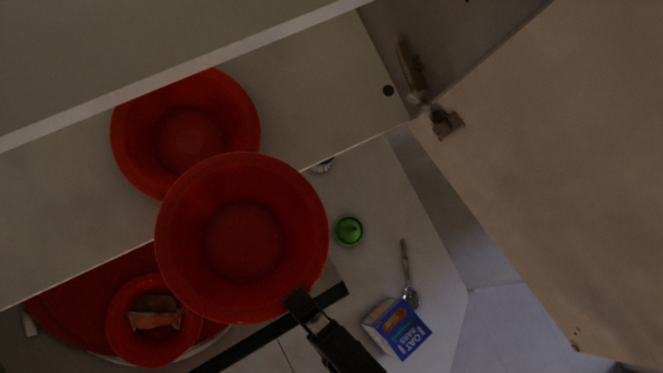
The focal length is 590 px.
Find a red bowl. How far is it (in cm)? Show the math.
Pixel: (179, 340)
Edge pixels: (117, 291), (179, 356)
Apparent size = √((179 - 117)² + (356 - 291)²) = 90 px
Actual size ≈ 14.1 cm
Distance from the camera = focal length × actual size / apparent size = 590 × 14.1 / 90 = 92.4 cm
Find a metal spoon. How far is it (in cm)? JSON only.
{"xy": [413, 295], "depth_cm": 138.3}
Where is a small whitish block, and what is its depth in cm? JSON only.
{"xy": [33, 328], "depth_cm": 95.9}
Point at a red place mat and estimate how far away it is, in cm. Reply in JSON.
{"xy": [44, 319], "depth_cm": 95.5}
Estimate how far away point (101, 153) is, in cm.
64.2
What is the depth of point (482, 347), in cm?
213.9
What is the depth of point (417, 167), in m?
1.678
